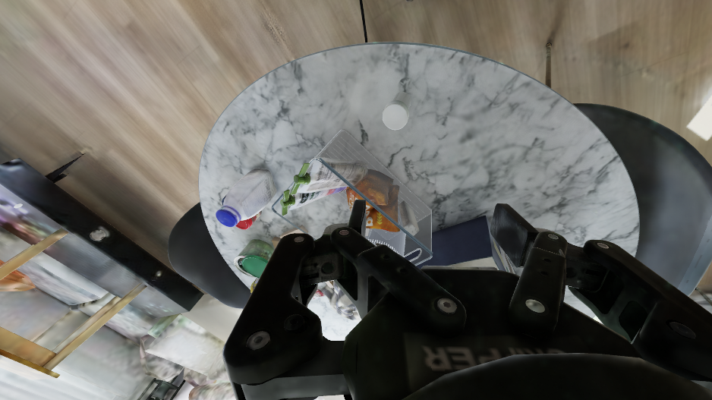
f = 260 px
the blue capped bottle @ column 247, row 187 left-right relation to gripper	left
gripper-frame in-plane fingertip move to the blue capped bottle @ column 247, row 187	left 29 cm, then down 10 cm
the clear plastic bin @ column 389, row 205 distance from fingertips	26 cm
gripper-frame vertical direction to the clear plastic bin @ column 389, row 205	down
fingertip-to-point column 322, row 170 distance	26 cm
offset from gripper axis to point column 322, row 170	left 12 cm, then down 4 cm
